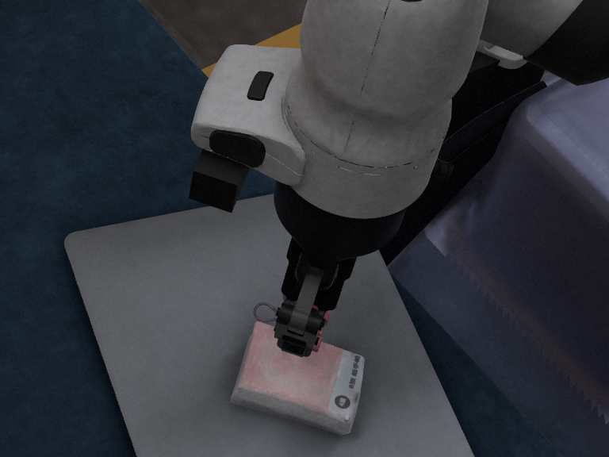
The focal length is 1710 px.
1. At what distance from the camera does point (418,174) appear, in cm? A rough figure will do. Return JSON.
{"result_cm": 90}
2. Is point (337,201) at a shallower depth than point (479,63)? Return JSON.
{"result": true}
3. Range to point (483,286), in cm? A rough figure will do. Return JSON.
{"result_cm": 140}
